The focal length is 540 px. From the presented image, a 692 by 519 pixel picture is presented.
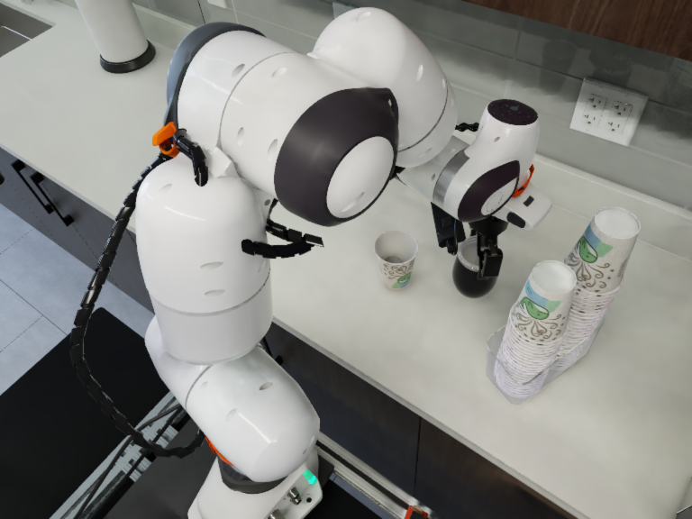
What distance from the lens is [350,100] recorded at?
38.0 cm

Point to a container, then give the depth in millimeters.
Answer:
[520,396], 938 millimeters

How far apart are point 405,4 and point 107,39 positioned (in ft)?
3.222

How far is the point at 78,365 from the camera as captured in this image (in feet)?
1.682

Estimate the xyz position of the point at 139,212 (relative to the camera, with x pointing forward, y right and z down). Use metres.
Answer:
(0.415, -0.158, -0.036)

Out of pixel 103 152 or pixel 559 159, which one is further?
pixel 103 152

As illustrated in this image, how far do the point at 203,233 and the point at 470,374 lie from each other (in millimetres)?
739

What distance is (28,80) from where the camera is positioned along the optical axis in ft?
5.687

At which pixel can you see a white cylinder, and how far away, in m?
(114,36), 1.632 m

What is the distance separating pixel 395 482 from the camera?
1.578m

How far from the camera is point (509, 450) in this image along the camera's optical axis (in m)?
0.929

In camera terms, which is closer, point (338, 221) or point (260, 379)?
point (338, 221)

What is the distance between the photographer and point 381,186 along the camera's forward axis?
1.357 ft

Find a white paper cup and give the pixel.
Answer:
(384, 250)

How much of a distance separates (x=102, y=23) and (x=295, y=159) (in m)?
1.535

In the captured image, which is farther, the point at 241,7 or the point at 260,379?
the point at 241,7

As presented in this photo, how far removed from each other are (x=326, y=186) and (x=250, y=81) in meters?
0.100

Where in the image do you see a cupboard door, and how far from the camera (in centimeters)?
(13,196), 216.4 centimeters

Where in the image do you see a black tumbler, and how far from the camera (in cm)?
(474, 291), 102.9 cm

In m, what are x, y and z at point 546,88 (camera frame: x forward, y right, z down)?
(1.080, 0.398, -0.339)

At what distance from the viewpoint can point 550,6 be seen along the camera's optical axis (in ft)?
2.007

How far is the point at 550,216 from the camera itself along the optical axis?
1231 millimetres
